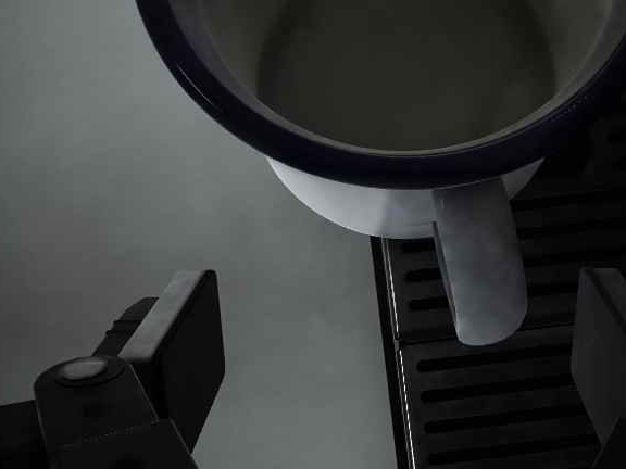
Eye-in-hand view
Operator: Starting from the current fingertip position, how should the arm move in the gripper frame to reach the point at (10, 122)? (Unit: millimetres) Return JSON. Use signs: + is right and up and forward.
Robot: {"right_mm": -144, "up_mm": 8, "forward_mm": 149}
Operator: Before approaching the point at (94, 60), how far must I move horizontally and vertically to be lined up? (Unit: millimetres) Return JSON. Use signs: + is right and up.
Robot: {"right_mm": -115, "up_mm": 29}
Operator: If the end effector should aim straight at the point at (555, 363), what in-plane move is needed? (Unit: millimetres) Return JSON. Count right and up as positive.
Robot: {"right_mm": 39, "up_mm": -31}
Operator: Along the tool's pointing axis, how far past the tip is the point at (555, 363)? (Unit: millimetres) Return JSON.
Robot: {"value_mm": 35}
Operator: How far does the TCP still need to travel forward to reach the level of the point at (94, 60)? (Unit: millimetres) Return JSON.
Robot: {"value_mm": 161}
